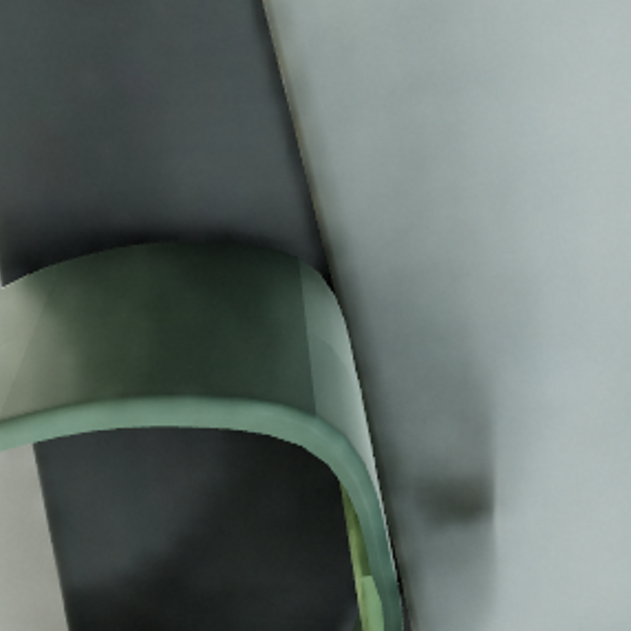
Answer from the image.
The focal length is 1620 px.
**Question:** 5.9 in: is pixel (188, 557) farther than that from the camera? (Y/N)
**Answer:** N

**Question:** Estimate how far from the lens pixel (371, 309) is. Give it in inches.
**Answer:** ~3.9 in

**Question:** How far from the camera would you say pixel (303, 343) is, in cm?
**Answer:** ~8.6 cm

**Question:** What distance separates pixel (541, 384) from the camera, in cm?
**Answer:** ~10.2 cm

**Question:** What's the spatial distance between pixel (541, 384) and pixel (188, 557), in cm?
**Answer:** ~2.7 cm

